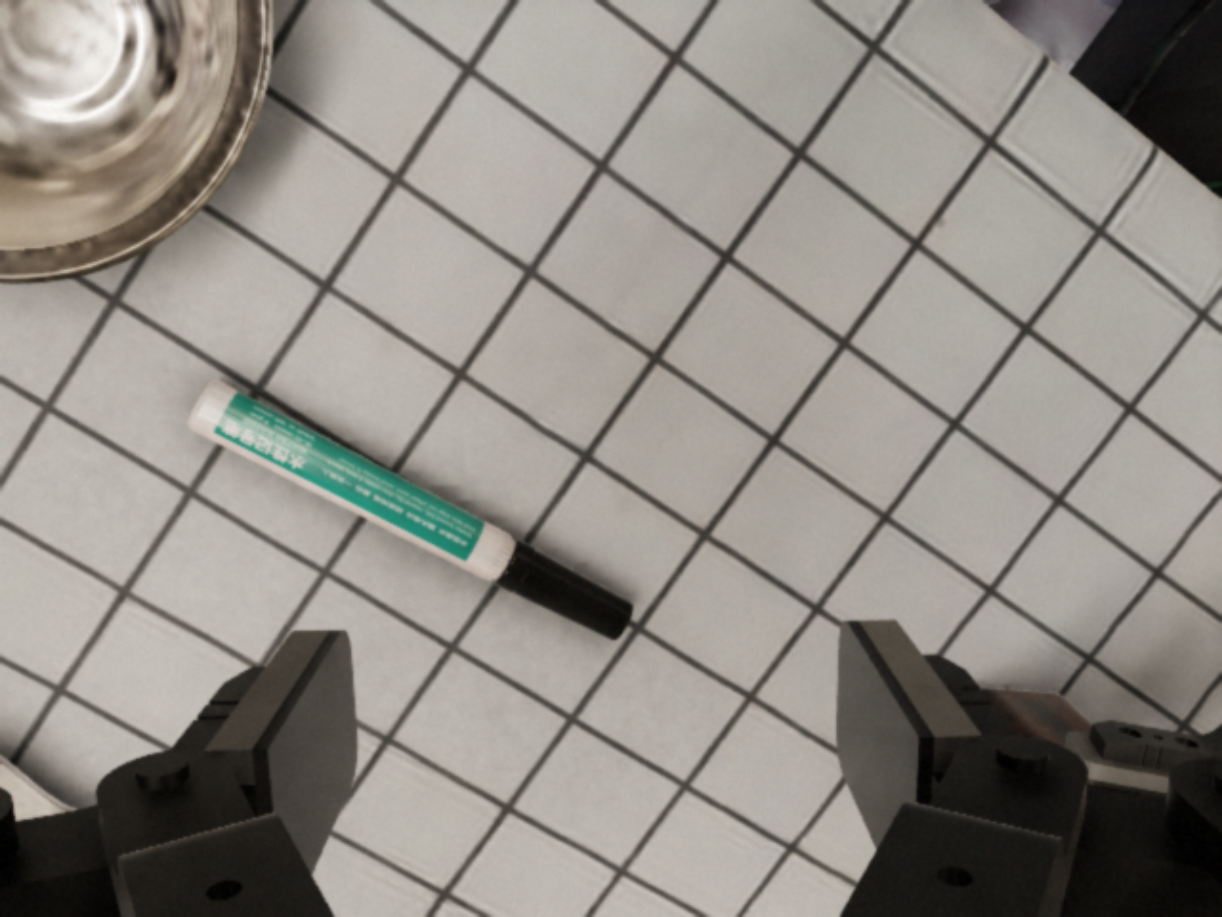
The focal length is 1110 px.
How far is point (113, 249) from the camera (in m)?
0.28
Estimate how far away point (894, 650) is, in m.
0.14
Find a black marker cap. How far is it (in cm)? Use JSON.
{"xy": [527, 570], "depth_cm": 34.7}
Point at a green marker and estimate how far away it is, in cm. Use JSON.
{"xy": [298, 449], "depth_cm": 33.0}
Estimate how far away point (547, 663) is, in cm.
37.0
